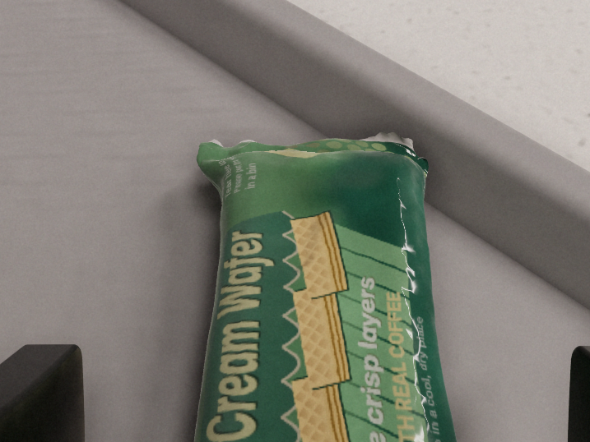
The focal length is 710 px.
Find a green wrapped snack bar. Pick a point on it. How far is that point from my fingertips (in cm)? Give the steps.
Where the fingertips would meet: at (324, 402), depth ≈ 9.9 cm
Green wrapped snack bar: at (291, 312), depth ≈ 11.3 cm
Ahead = object depth − fingertip depth = 11.3 − 9.9 = 1.4 cm
Right of the fingertips ≈ -0.5 cm
Down from the fingertips ≈ -1.0 cm
Straight-line distance = √(ahead² + right² + down²) = √(1.4² + (-0.5)² + (-1.0)²) = 1.8 cm
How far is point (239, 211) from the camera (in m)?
0.13
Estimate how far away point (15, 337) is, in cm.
14.1
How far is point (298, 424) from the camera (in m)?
0.10
